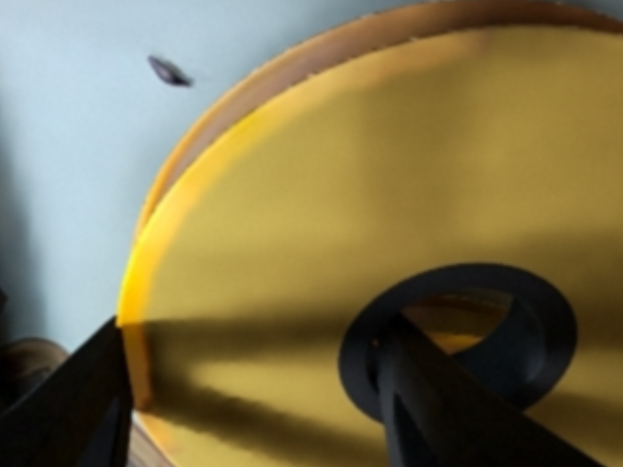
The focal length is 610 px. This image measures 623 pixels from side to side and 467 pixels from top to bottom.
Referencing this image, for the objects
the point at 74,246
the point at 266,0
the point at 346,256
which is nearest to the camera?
the point at 346,256

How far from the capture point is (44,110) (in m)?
0.13

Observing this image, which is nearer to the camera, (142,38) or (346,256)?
(346,256)

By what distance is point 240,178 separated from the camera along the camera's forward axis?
3.56 inches

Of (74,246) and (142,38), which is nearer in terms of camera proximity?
(142,38)

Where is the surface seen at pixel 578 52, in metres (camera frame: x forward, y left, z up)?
(0.084, -0.035, 0.025)

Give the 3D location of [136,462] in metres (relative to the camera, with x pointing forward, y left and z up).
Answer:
(0.204, 0.058, -0.074)

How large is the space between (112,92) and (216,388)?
6.7 cm

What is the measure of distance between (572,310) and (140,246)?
7.4 centimetres

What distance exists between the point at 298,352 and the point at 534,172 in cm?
5.0

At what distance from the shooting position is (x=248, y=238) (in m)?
0.10

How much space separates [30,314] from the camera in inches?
6.49

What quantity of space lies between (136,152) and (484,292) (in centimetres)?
10.0

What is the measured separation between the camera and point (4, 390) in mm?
174

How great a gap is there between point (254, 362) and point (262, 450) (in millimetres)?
24

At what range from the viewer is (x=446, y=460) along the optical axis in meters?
0.08

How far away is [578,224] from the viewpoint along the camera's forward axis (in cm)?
10.1

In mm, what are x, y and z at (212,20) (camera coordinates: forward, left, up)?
(124, 21, 45)

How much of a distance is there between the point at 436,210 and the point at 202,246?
3.7cm

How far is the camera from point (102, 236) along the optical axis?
0.500 feet

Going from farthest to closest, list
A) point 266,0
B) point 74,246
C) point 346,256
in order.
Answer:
point 74,246, point 266,0, point 346,256

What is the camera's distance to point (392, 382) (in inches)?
4.24
